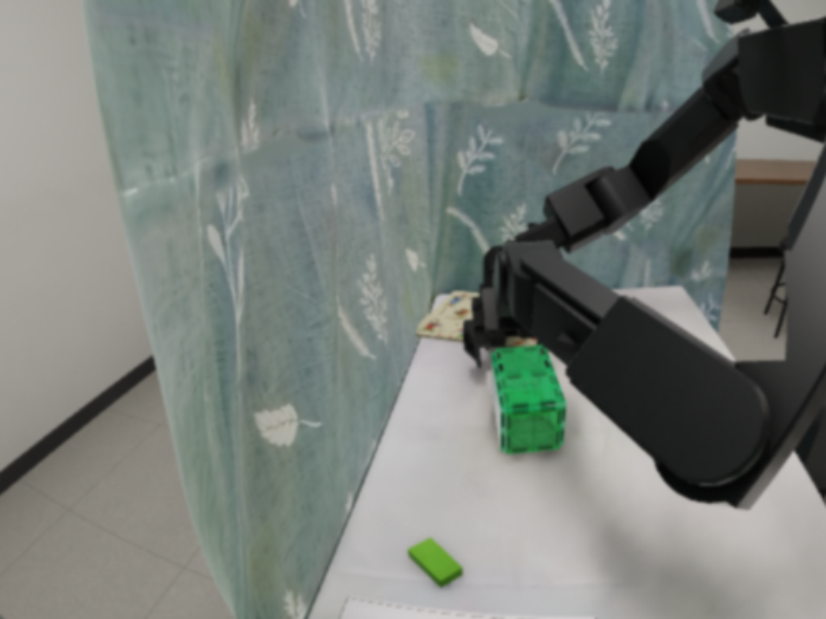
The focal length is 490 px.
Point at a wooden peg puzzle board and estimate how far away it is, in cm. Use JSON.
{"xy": [449, 311], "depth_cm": 106.9}
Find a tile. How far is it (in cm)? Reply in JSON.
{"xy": [534, 387], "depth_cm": 62.7}
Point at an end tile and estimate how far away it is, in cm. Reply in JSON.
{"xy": [519, 423], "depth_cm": 59.7}
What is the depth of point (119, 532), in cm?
123.5
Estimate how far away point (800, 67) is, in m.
0.41
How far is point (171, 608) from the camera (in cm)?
98.1
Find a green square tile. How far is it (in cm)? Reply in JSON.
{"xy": [524, 363], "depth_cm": 69.0}
